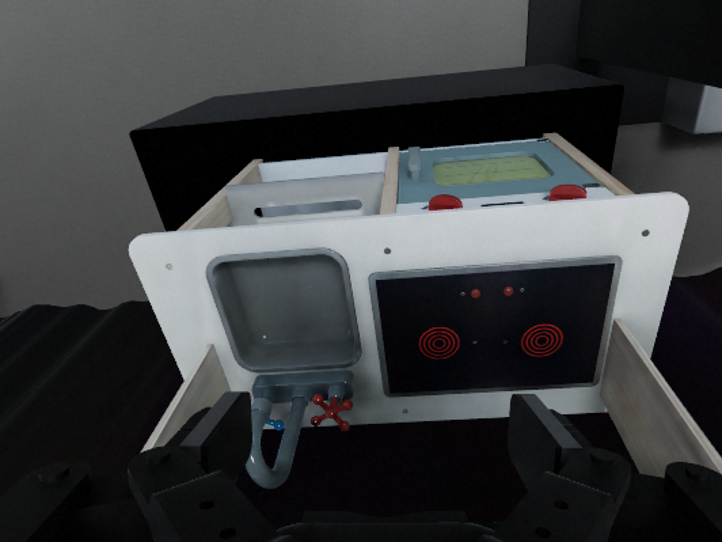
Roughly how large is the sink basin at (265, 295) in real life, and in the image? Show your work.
Actual span ≈ 16.2 cm
Opposite edges: (219, 316), (354, 306)
Span in the image = sqrt((354 - 219)^2 + (316 - 306)^2) = 135 px
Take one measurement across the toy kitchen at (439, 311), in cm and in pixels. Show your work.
Actual span ≈ 60.4 cm
Opposite edges: (150, 305), (660, 316)
Span in the image = sqrt((660 - 150)^2 + (316 - 305)^2) = 510 px
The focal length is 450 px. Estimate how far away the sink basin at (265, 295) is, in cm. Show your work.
Distance from the camera = focal length * actual span / span in the image = 450 * 16.2 / 135 = 54.0 cm
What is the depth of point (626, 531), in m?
0.099
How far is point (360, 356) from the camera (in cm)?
57.1
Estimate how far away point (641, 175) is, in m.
1.245
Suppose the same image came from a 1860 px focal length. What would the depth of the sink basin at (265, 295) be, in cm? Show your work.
Distance from the camera = focal length * actual span / span in the image = 1860 * 16.2 / 135 = 223.2 cm
